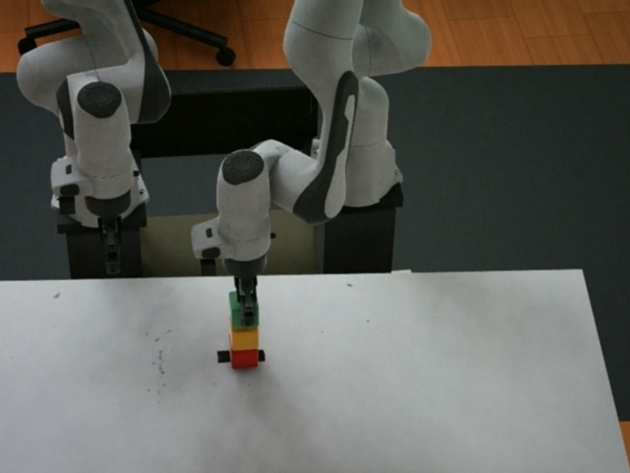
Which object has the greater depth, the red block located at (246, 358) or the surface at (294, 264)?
The surface at (294, 264)
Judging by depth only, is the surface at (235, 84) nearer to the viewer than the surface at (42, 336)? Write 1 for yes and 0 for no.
0
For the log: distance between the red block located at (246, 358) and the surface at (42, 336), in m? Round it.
0.4m
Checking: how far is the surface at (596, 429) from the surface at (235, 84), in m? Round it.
2.2m
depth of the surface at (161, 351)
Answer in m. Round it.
2.9m
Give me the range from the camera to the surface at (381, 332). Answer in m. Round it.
3.0m
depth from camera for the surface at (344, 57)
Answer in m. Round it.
2.6m
